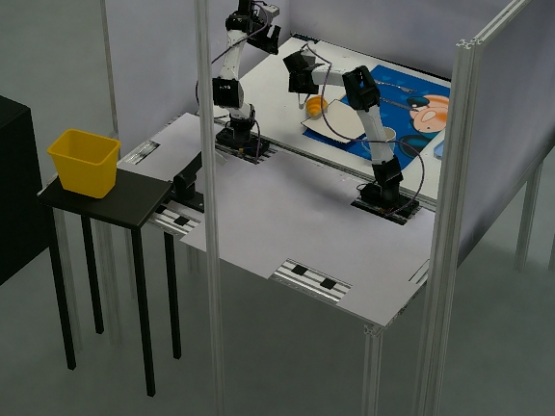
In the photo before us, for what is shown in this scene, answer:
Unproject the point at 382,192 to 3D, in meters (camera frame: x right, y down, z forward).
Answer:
(0.352, -0.054, 3.982)

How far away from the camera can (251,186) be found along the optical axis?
4.10 metres

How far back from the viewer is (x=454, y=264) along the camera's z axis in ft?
11.99

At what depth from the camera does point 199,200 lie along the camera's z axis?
401.0 centimetres

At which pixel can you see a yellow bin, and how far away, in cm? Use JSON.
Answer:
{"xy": [77, 173], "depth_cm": 388.1}

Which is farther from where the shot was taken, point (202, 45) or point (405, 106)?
point (405, 106)

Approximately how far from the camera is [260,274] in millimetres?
3738

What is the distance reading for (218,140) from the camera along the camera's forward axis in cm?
430.3

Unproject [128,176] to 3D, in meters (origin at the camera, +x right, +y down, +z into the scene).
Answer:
(-0.509, -0.107, 4.024)

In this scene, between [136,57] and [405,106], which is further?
[405,106]

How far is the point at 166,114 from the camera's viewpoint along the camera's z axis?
14.402 feet

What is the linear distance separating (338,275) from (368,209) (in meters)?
0.38

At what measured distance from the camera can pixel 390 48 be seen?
4.73 metres

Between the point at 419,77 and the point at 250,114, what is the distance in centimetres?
82.9

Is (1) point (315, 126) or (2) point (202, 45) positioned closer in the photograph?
(2) point (202, 45)

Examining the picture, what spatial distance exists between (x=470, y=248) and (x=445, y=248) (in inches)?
15.96

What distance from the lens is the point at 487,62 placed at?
11.035 ft

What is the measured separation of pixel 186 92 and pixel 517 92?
1307 mm
